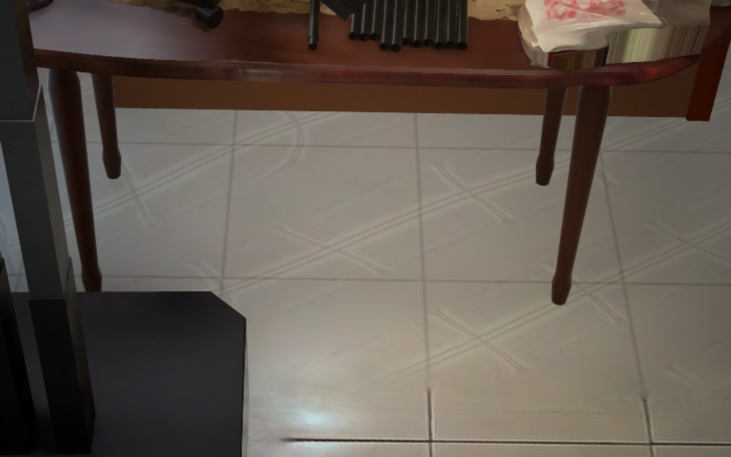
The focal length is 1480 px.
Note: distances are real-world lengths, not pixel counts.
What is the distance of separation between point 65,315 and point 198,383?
0.38 m

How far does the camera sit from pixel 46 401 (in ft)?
7.70

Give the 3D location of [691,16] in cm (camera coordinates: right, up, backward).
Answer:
(49.3, 32.0, -224.3)

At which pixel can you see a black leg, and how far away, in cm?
(312, 17), 228.6 cm

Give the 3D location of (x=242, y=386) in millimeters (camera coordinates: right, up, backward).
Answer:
(-198, -253, -2380)

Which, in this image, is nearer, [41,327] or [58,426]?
[41,327]

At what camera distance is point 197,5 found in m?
2.28

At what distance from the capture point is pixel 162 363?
2.41 metres

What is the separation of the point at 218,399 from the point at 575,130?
0.77 meters

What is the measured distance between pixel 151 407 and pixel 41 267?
0.43 meters

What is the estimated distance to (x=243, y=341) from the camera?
2.45 meters

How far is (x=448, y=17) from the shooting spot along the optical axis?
90.54 inches

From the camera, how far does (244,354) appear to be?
2428 millimetres

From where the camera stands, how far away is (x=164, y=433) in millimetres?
2308

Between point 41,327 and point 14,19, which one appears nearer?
point 14,19

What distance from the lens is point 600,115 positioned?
8.281 ft

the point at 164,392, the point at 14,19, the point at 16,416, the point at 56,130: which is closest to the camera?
the point at 14,19

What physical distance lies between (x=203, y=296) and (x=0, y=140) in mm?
743
